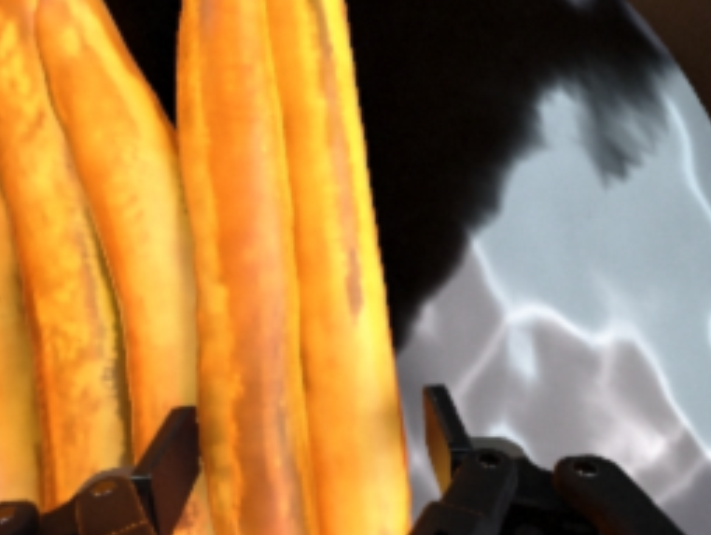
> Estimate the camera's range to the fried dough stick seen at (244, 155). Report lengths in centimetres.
Approx. 14.2 cm
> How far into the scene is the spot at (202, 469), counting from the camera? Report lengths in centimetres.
Approx. 15.2 cm
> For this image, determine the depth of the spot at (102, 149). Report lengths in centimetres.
Approx. 14.6 cm
